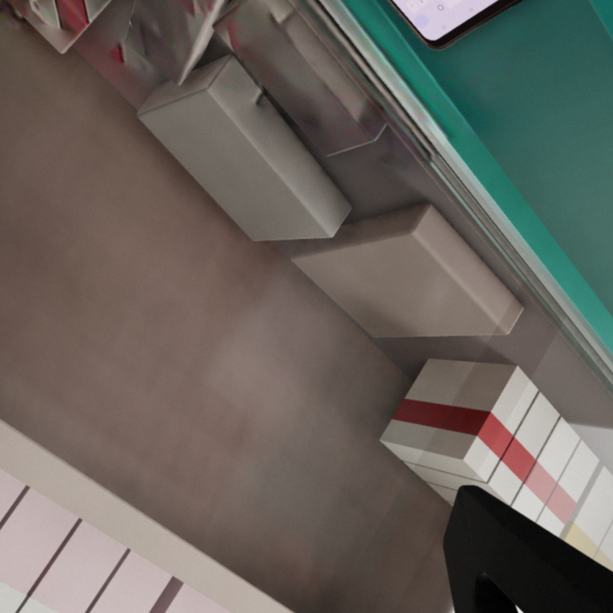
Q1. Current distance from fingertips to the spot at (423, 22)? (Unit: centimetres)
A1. 35.8

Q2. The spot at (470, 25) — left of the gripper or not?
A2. no

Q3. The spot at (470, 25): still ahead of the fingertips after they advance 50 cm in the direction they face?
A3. no

